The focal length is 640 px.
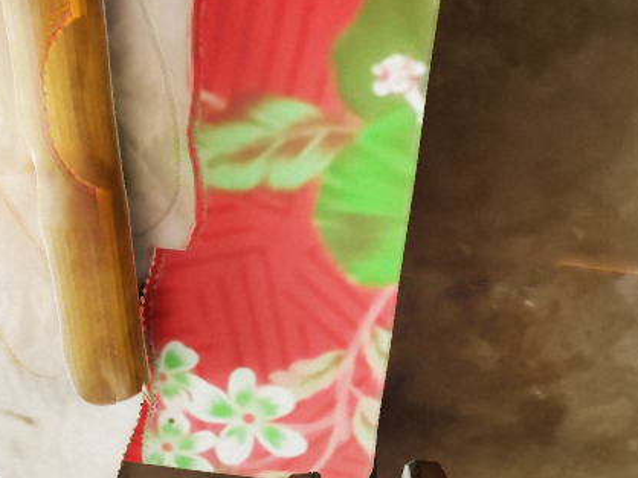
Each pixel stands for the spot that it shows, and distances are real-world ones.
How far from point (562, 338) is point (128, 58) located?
490 millimetres

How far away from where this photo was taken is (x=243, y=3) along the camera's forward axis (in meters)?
0.184

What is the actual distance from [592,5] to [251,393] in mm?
411

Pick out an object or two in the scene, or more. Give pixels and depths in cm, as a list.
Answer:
- hammer (74, 158): 17.4 cm

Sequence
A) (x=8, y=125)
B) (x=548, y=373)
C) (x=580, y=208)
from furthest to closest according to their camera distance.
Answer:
1. (x=548, y=373)
2. (x=580, y=208)
3. (x=8, y=125)

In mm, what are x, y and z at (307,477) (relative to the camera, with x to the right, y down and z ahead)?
(-2, 35, 92)

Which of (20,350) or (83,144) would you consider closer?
(83,144)

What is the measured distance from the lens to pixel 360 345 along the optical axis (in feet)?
0.710

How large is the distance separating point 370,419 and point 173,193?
0.104 meters

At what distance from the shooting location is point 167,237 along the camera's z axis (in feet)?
0.669

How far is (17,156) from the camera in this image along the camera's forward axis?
198mm

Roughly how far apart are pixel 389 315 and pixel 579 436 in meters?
0.479

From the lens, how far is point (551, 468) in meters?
0.615

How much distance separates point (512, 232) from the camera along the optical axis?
54.1 centimetres

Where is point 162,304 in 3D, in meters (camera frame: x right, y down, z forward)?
(-0.052, 0.022, 0.215)

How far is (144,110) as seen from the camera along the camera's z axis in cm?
19.2

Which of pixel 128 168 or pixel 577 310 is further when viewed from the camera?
pixel 577 310

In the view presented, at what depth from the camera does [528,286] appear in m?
0.555
